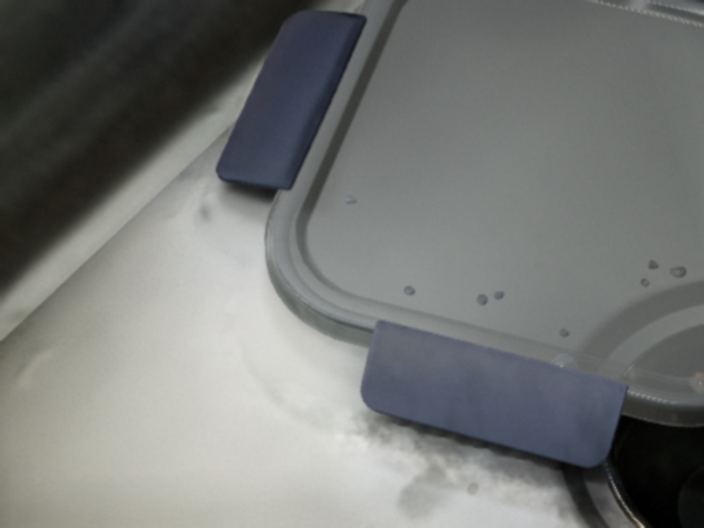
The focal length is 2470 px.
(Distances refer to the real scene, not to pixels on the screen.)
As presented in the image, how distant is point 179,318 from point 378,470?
82mm

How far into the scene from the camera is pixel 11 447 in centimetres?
73.7

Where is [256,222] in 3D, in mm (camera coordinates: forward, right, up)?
(785, -30, 13)

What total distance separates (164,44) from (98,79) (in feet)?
0.092

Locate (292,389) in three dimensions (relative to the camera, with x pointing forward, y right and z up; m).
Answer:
(0.750, -0.018, -0.038)

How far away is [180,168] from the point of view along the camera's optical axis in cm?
79.6

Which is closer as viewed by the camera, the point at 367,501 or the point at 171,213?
the point at 367,501

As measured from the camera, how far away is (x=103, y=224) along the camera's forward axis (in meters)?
0.783

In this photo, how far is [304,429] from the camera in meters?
0.742

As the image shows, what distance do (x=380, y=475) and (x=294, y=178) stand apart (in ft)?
0.339

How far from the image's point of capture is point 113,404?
0.746 meters

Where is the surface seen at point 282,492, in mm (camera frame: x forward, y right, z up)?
(730, -21, -68)

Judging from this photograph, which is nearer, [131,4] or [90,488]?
[90,488]

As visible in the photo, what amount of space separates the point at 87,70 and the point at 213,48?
49mm

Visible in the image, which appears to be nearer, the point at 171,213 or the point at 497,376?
the point at 497,376

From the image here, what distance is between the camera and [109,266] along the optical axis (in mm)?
775

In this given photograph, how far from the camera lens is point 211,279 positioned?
2.534ft

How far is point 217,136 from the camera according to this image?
804 millimetres

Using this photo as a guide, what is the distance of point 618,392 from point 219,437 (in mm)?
120

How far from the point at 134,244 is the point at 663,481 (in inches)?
7.22

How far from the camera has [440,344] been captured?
0.735 meters
